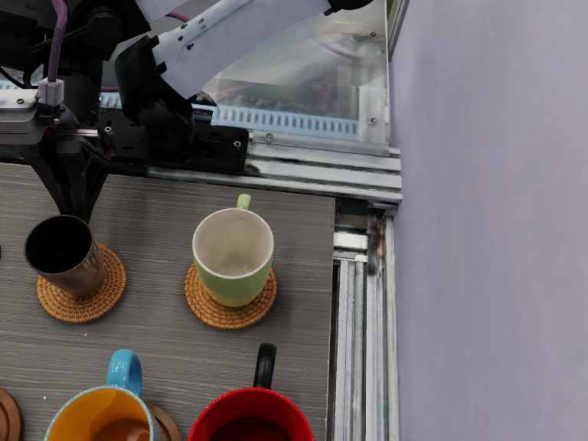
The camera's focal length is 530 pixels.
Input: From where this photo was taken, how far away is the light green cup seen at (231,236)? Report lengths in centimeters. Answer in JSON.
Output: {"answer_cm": 60.0}
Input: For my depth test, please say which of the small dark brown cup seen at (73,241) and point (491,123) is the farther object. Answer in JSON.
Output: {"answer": "small dark brown cup seen at (73,241)"}
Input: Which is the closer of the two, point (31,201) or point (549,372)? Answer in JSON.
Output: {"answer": "point (549,372)"}
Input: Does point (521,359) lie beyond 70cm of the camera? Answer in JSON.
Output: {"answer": false}
